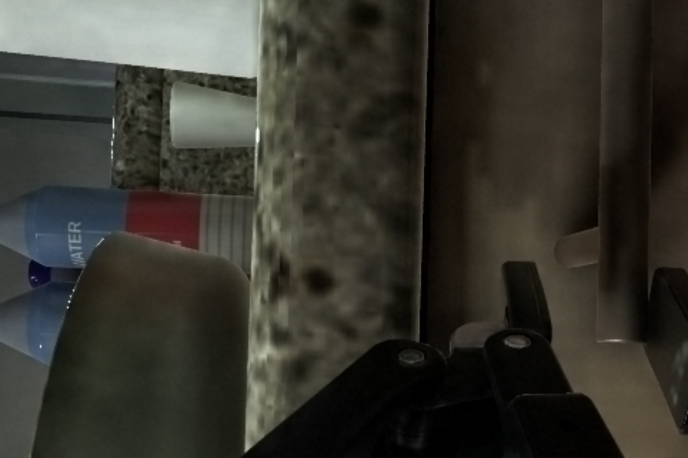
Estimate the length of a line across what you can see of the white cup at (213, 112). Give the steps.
Real size ~ 4.4 cm
Edge pixels: (213, 88), (213, 148)
Size in pixels = 148 - 88 = 60 px
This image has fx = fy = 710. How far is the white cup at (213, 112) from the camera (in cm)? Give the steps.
Distance = focal length * real size / size in pixels = 710 * 4.4 / 60 = 52.1 cm
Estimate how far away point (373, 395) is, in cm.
10.7
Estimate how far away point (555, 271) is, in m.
0.20
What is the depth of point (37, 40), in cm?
41.1
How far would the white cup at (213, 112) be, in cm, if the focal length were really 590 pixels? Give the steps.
Distance = focal length * real size / size in pixels = 590 * 4.4 / 60 = 43.3 cm
